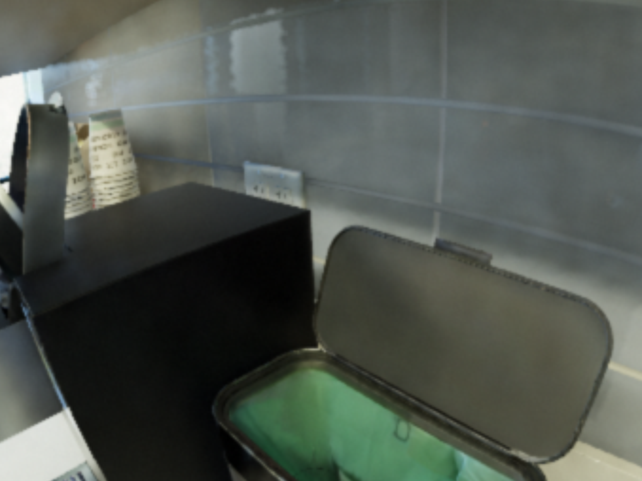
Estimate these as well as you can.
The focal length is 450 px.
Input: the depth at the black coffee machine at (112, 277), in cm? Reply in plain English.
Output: Depth: 26.3 cm.
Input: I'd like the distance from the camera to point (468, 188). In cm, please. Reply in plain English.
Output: I'd estimate 40.2 cm.
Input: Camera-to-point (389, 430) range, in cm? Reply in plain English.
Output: Point (389, 430) sits about 32.9 cm away.
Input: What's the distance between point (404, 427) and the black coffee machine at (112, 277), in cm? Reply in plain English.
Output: 23.6 cm or so.
